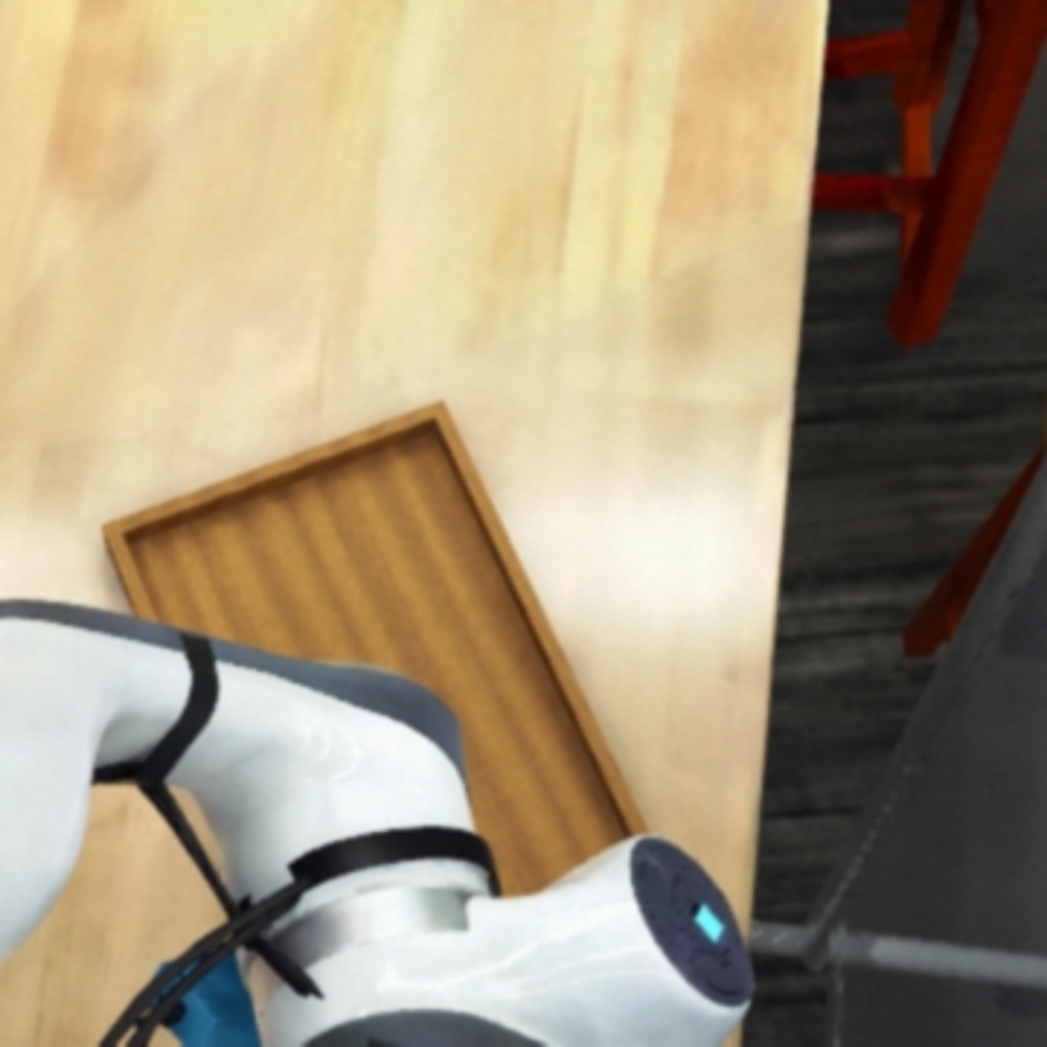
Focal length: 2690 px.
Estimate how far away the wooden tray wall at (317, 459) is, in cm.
140.0
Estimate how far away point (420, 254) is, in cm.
146.6
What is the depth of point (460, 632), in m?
1.365
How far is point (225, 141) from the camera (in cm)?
149.8
